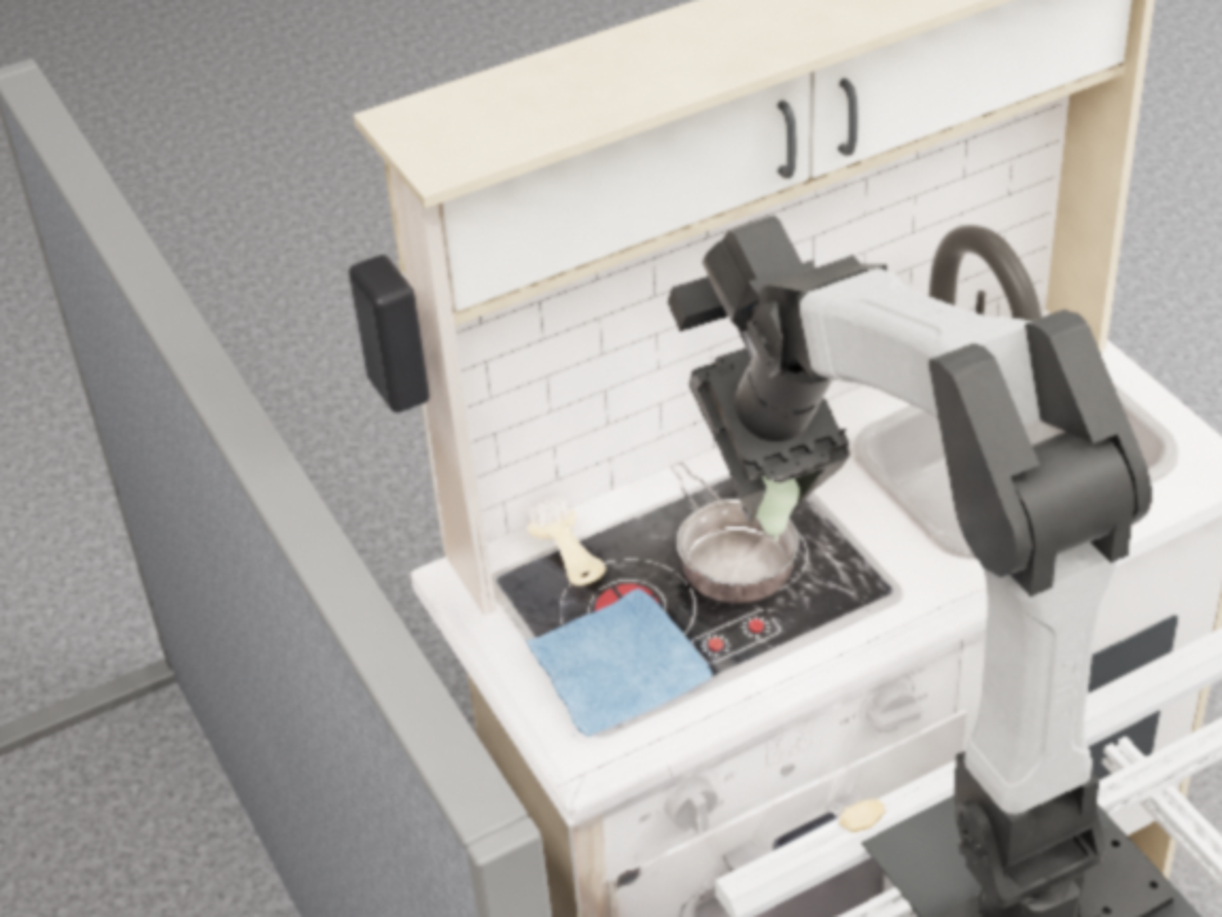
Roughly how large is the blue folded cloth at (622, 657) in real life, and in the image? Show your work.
Actual span ~ 10.9 cm
Edges: (556, 691), (679, 630)
Span in the image = sqrt((679 - 556)**2 + (691 - 630)**2) = 137 px
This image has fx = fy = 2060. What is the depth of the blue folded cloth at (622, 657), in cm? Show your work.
Depth = focal length * actual span / span in the image = 2060 * 10.9 / 137 = 163.9 cm
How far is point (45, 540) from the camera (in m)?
2.64
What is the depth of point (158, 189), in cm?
320.0
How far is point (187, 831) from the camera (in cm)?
229.0
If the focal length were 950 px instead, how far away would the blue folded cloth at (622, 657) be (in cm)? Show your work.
Depth = focal length * actual span / span in the image = 950 * 10.9 / 137 = 75.6 cm
